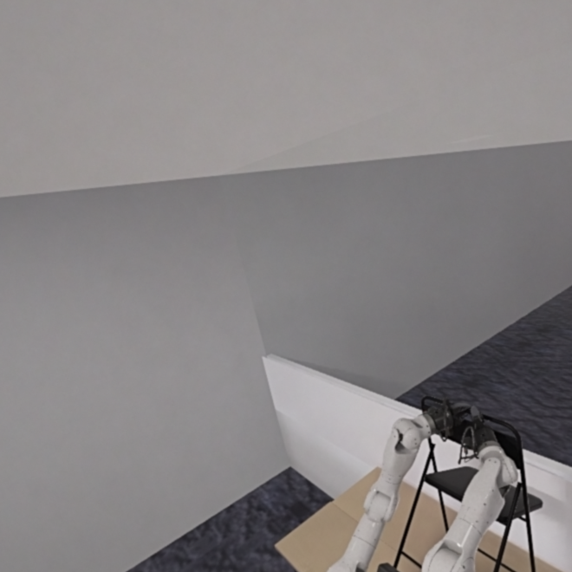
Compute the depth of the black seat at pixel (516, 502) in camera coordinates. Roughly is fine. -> 112 centimeters
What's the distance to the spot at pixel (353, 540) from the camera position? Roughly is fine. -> 124 centimeters
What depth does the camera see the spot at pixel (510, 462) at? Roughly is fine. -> 98 centimeters
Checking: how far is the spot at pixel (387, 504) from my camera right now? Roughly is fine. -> 127 centimeters
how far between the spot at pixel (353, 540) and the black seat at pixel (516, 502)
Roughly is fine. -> 58 centimeters
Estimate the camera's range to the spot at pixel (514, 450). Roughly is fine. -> 112 centimeters
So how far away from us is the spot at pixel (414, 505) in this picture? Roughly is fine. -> 142 centimeters
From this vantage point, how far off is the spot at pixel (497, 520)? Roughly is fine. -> 112 centimeters
